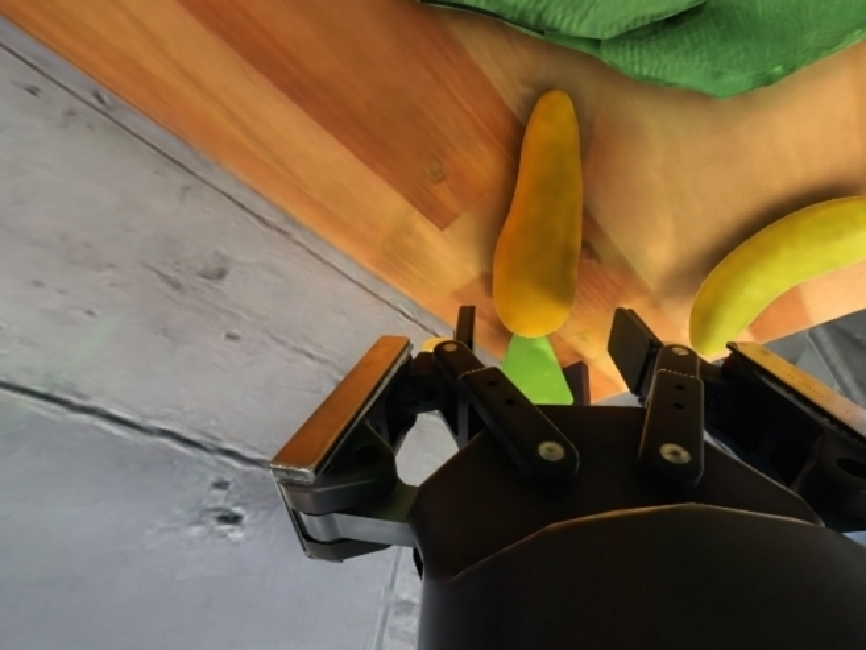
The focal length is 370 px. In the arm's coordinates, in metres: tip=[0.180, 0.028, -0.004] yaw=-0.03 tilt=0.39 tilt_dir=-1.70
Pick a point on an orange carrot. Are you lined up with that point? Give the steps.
Orange carrot: at (519, 272)
Spot straight below the gripper: (541, 307)
Offset right in the image ≈ -0.011 m
Offset up in the image ≈ 0.016 m
Image right, in the arm's axes = (cos(yaw), sin(yaw)) = (cos(-0.03), sin(-0.03)) = (1.000, -0.030)
Image up, in the arm's axes = (-sin(yaw), cos(yaw)) = (0.030, 1.000)
Move = offset right × image right + offset up × image up = -0.011 × (1.000, -0.030) + 0.016 × (0.030, 1.000) = (-0.011, 0.016) m
Target = tip + move = (0.180, 0.028) + (-0.011, 0.016) = (0.169, 0.044) m
Distance to move = √((-0.011)² + 0.016²) = 0.019 m
Lined up (within 0.02 m)? 0.019 < 0.02, so yes
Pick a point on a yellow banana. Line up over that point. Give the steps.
Yellow banana: at (753, 266)
Spot straight below the gripper: (541, 307)
Offset right in the image ≈ 0.091 m
Offset up in the image ≈ 0.019 m
Image right, in the arm's axes = (cos(yaw), sin(yaw)) = (cos(-0.03), sin(-0.03)) = (1.000, -0.030)
Image up, in the arm's axes = (-sin(yaw), cos(yaw)) = (0.030, 1.000)
Move = offset right × image right + offset up × image up = 0.091 × (1.000, -0.030) + 0.019 × (0.030, 1.000) = (0.092, 0.016) m
Target = tip + move = (0.180, 0.028) + (0.092, 0.016) = (0.272, 0.044) m
Distance to move = √(0.092² + 0.016²) = 0.093 m
Lined up before moving (within 0.02 m)? 0.093 ≥ 0.02, so no
